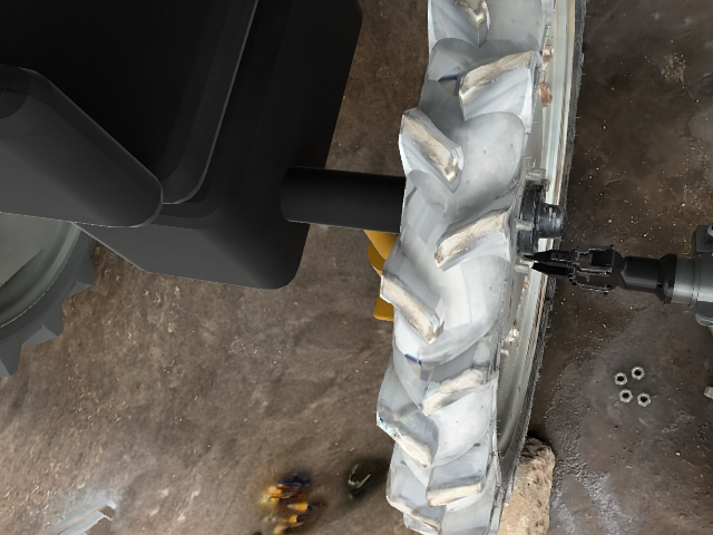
Between pixel 475,84 and the black wheel hub at pixel 531,206, the more distant from the lens is the black wheel hub at pixel 531,206.
Between pixel 450,51 and pixel 95,2, the more distant from the lens is pixel 95,2.
Between pixel 178,234 and pixel 61,54, the more distant from the lens is pixel 178,234.
Along the camera's viewing axis, pixel 0,35 is 1.056 meters out.
